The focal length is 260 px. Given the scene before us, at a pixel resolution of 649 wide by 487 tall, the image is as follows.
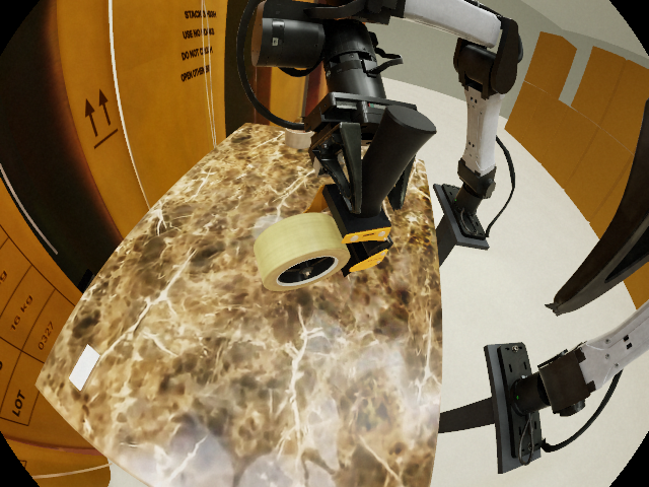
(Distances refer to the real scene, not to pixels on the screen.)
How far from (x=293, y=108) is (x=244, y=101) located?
1.769 ft

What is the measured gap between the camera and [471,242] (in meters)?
0.51

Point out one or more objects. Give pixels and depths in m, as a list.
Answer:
- white paper label (76, 375): 0.219 m
- pale yellow tape roll (303, 232): 0.269 m

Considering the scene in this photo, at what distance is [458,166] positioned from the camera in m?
0.51

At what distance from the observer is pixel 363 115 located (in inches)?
7.67

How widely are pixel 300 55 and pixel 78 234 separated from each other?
1038 mm

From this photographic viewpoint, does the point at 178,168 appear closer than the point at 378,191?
No

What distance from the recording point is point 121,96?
449 mm

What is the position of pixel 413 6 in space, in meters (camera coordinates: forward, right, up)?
(0.176, 0.092, 0.245)

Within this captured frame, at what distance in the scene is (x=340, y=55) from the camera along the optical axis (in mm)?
204

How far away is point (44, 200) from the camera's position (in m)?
0.55

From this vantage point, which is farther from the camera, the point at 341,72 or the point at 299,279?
the point at 299,279

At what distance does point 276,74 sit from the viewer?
4.251ft

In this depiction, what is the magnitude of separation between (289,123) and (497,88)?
0.31 metres

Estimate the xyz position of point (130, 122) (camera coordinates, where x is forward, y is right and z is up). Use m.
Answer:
(0.519, -0.540, 0.337)

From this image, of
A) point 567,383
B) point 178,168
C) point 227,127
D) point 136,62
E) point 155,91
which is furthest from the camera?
point 227,127

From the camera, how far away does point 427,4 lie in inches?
7.05

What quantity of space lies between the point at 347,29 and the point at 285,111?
1663 mm
